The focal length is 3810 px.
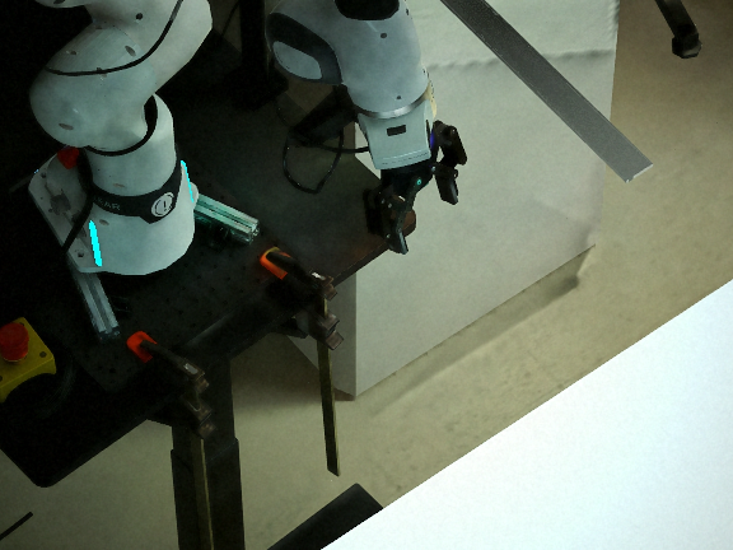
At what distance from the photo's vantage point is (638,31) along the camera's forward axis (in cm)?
609.2

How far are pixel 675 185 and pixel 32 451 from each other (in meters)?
1.643

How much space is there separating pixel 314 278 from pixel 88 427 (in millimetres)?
334

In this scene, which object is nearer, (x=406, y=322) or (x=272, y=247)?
(x=272, y=247)

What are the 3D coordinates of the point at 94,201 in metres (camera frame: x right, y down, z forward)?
(-0.328, -0.088, 4.598)

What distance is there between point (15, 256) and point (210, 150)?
11.60 inches

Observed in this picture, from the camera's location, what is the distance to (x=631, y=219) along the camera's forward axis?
5.872 meters

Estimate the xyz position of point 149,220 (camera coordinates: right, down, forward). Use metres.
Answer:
(-0.262, -0.065, 4.604)

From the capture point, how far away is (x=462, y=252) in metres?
5.575

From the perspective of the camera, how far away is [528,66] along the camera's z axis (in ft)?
8.858

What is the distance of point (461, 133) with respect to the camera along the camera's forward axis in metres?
5.333

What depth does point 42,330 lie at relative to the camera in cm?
463.4

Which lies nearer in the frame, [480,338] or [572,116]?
[572,116]

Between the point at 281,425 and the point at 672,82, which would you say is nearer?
the point at 281,425

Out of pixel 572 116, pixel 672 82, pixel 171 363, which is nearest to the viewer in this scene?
pixel 572 116

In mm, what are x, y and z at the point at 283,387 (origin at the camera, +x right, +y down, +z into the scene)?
(-125, 168, 5687)

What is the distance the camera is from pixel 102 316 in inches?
183.03

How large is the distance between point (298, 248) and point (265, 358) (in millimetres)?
987

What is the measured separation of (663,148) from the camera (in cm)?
595.4

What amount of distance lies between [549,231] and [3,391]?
136.9cm

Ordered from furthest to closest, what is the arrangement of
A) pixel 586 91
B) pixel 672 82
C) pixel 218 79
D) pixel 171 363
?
1. pixel 672 82
2. pixel 586 91
3. pixel 218 79
4. pixel 171 363

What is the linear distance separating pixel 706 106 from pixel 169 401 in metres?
1.633

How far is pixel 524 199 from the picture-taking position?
18.332 ft
